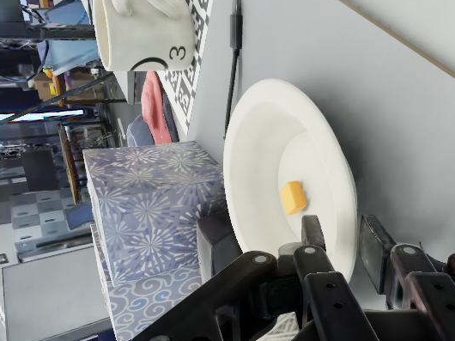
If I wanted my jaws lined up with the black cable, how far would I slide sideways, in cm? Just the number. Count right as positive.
-6.4
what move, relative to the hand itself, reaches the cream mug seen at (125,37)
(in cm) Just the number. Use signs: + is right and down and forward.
(-18.7, -11.7, +23.1)
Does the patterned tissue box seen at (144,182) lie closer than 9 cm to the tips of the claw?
no
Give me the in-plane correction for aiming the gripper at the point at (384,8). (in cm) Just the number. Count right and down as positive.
(+2.8, -11.0)
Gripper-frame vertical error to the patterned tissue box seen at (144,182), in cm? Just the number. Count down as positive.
+2.1
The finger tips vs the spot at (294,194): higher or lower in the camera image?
lower
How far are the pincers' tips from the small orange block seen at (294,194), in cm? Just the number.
8.6
